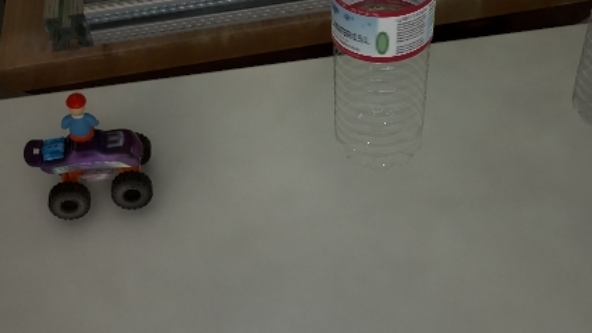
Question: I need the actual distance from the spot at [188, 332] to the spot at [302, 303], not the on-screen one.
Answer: About 6.9 cm

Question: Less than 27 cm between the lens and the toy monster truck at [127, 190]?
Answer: No

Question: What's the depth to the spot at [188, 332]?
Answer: About 49.1 cm

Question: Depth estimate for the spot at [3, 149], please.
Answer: About 61.9 cm

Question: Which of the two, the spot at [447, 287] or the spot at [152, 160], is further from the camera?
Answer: The spot at [152, 160]

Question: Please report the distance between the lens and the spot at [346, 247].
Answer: About 52.9 cm

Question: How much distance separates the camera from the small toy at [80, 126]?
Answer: About 53.6 cm

